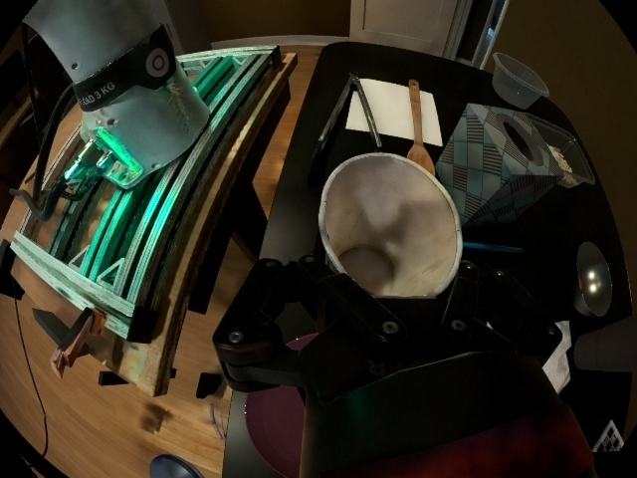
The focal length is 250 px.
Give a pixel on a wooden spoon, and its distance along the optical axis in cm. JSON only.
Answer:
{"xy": [420, 150], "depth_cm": 35.9}

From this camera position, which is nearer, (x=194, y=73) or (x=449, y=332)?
(x=449, y=332)

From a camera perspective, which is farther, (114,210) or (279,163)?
(279,163)

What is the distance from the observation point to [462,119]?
0.259m

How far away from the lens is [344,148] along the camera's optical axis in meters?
0.373

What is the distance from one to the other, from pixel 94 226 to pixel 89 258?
9.6cm

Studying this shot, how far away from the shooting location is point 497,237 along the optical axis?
1.015 ft

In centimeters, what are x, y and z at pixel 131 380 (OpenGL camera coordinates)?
(-20.5, -15.6, -19.5)

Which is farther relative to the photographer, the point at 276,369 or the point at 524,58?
the point at 524,58

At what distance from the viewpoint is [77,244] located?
0.845 ft

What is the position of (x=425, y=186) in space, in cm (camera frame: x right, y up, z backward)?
(6.9, 3.3, -15.0)

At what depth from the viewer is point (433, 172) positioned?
341 mm

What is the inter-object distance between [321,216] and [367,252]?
0.121 m

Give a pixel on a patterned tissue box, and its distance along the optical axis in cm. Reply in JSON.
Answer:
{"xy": [495, 149], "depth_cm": 21.3}

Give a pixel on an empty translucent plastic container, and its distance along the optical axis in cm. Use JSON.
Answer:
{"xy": [522, 89], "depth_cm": 38.4}

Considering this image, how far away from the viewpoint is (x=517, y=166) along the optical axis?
200 millimetres

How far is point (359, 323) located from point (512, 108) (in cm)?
69.0

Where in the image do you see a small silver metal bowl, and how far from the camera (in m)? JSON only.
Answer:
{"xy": [587, 268], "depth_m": 0.258}

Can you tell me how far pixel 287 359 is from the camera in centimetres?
7.8

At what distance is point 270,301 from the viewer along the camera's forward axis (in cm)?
12.0

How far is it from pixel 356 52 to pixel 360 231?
21.65 inches
